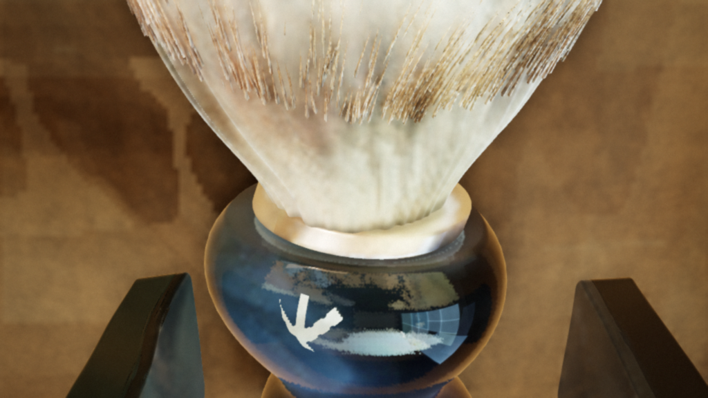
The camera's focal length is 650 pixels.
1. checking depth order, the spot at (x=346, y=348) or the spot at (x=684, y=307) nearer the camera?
the spot at (x=346, y=348)
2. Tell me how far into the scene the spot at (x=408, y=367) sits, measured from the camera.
0.080 m
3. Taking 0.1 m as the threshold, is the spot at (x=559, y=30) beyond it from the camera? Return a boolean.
false
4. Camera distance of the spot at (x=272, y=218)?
0.081 m
